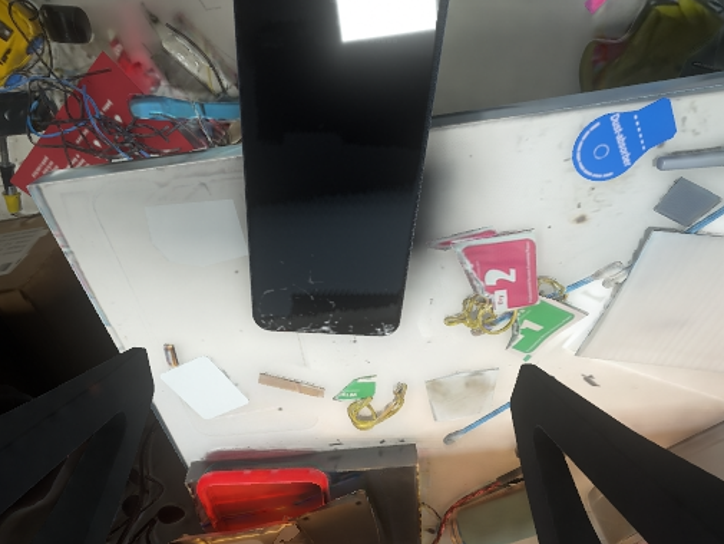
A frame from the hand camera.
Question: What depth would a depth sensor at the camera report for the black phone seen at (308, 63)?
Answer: 17.5 cm

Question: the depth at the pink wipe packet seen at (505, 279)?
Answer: 22.9 cm

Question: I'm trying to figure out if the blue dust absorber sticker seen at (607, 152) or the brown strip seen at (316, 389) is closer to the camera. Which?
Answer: the blue dust absorber sticker

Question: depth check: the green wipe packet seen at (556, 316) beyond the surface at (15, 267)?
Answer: nope

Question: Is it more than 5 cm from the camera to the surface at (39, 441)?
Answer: yep

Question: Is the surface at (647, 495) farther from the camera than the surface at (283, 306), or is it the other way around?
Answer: the surface at (283, 306)

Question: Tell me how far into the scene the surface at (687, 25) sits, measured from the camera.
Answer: 83.0 cm

